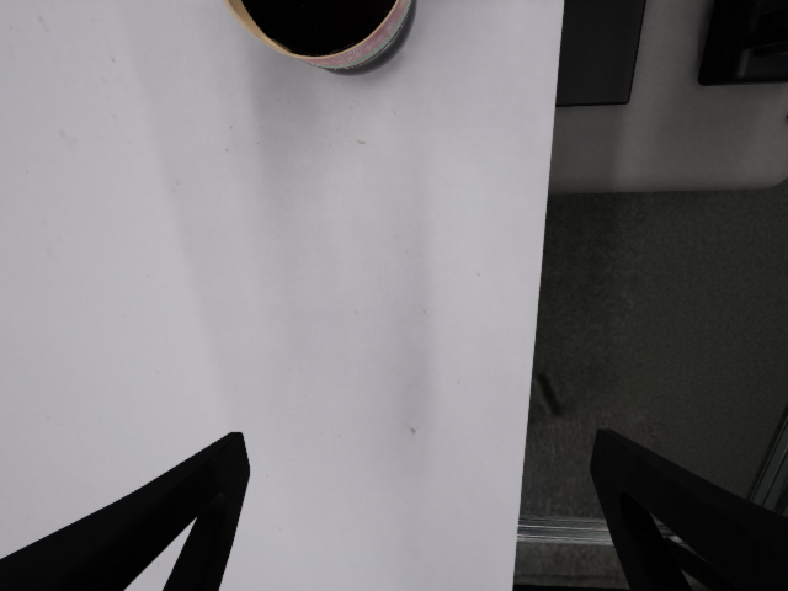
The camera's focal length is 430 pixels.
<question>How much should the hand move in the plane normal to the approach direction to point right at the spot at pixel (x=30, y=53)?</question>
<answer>21 centimetres left / 11 centimetres up</answer>
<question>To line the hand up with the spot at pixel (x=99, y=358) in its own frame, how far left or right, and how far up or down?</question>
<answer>22 centimetres left / 8 centimetres down</answer>
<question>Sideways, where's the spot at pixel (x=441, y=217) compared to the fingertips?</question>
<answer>2 centimetres right</answer>
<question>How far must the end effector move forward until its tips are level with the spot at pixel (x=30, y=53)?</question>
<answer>roughly 17 centimetres</answer>
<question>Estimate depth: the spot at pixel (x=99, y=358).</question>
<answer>roughly 31 centimetres</answer>
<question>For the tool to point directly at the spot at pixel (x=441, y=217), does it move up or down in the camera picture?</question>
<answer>up</answer>
